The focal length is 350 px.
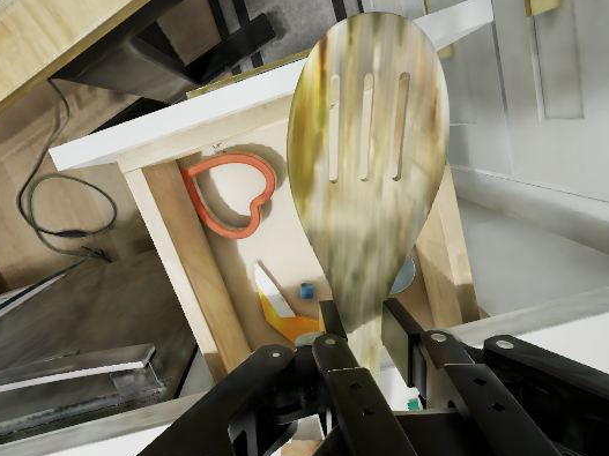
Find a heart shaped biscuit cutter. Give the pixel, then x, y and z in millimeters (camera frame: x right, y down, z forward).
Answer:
(215, 226), at (-103, -2, 398)

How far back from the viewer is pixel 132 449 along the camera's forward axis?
0.29 meters

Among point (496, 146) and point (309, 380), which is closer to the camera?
point (309, 380)

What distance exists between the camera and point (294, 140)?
131 millimetres

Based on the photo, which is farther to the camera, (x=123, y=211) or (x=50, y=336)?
(x=123, y=211)

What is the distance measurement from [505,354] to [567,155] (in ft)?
1.23

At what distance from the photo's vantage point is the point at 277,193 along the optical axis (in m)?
0.43

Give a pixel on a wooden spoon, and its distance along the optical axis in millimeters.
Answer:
[361,221], 146 millimeters

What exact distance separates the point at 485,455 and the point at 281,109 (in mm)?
286

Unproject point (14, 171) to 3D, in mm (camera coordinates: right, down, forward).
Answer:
(-953, -187, 1095)

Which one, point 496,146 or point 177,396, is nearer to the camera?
point 177,396

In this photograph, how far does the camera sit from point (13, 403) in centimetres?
43.2

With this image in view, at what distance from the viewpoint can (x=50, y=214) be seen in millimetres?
1138

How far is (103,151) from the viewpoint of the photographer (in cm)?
28.4

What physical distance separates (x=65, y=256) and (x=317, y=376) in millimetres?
1364

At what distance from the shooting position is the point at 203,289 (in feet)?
1.25

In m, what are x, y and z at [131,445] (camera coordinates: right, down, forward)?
(-0.148, 0.186, 0.291)

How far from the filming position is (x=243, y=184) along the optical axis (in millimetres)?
428

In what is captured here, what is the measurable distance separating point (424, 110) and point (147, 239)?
1.21 meters
